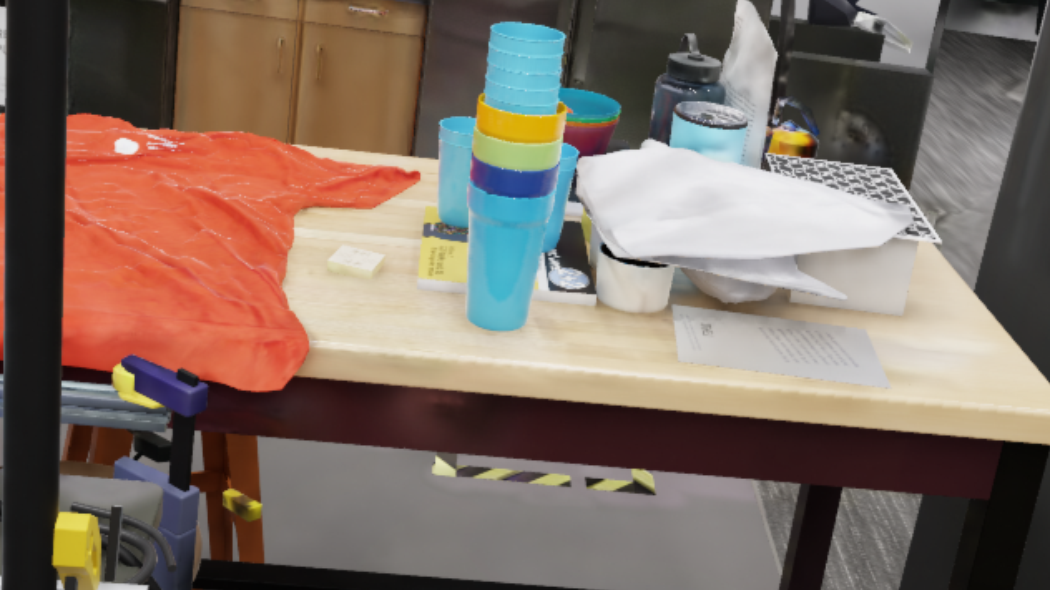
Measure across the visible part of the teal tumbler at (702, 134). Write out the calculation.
Physical size: about 8.6 cm
Opposite edges: (671, 128), (744, 144)
Apparent size = sqrt((744 - 671)^2 + (144 - 128)^2) = 75 px
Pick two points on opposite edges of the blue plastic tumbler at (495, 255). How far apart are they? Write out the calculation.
Physical size: about 7.1 cm
Opposite edges: (468, 252), (539, 261)
Apparent size = sqrt((539 - 468)^2 + (261 - 252)^2) = 72 px
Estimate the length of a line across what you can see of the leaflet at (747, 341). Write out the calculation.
Physical size: about 21.5 cm
Opposite edges: (674, 332), (878, 359)
Apparent size = sqrt((878 - 674)^2 + (359 - 332)^2) = 206 px
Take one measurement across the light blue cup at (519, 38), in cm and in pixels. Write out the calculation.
Physical size: about 7.0 cm
Opposite edges: (490, 36), (563, 43)
Apparent size = sqrt((563 - 490)^2 + (43 - 36)^2) = 73 px
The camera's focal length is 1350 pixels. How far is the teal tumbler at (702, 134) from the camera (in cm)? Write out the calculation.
Depth = focal length * physical size / apparent size = 1350 * 8.6 / 75 = 154.8 cm
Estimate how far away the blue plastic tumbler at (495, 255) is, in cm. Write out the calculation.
Depth = focal length * physical size / apparent size = 1350 * 7.1 / 72 = 133.1 cm
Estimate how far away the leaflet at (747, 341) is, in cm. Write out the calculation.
Depth = focal length * physical size / apparent size = 1350 * 21.5 / 206 = 140.9 cm
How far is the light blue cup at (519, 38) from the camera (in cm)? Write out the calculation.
Depth = focal length * physical size / apparent size = 1350 * 7.0 / 73 = 129.5 cm
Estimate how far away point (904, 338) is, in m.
1.473
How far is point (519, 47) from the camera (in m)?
1.271
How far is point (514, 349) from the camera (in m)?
1.327
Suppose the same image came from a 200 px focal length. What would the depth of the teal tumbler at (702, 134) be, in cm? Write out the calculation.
Depth = focal length * physical size / apparent size = 200 * 8.6 / 75 = 22.9 cm
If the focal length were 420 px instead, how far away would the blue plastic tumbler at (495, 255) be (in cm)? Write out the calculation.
Depth = focal length * physical size / apparent size = 420 * 7.1 / 72 = 41.4 cm
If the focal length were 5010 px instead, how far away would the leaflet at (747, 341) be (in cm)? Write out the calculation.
Depth = focal length * physical size / apparent size = 5010 * 21.5 / 206 = 522.9 cm
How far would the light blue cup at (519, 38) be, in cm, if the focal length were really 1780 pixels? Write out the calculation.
Depth = focal length * physical size / apparent size = 1780 * 7.0 / 73 = 170.7 cm
